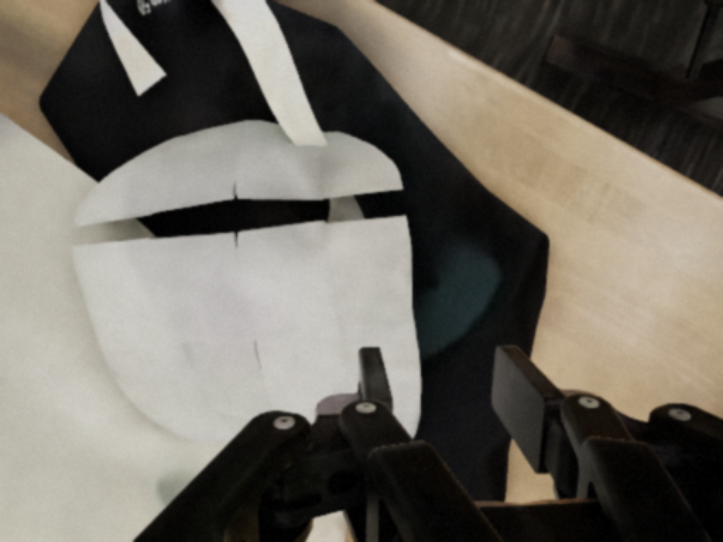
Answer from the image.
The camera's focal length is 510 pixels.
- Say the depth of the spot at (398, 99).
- 321 mm
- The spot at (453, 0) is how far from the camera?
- 1255 mm
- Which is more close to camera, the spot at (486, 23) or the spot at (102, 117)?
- the spot at (102, 117)
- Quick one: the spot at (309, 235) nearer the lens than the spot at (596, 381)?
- yes
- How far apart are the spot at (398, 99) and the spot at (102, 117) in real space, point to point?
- 193 mm
